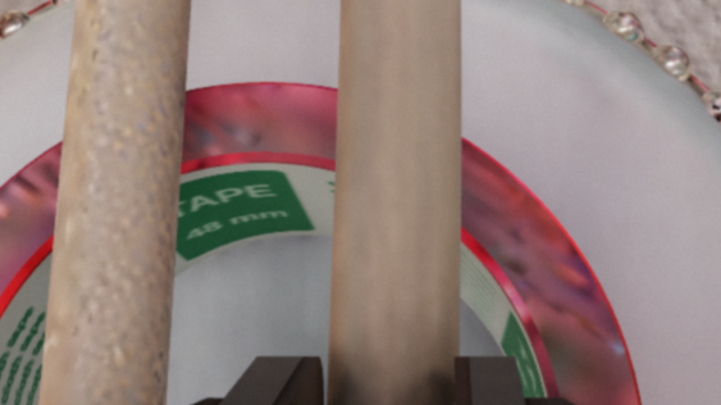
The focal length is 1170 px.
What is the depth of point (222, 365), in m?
0.207
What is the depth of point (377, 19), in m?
0.140
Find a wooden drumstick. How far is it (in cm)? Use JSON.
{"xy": [118, 200], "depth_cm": 14.9}
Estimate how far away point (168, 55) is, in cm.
15.8
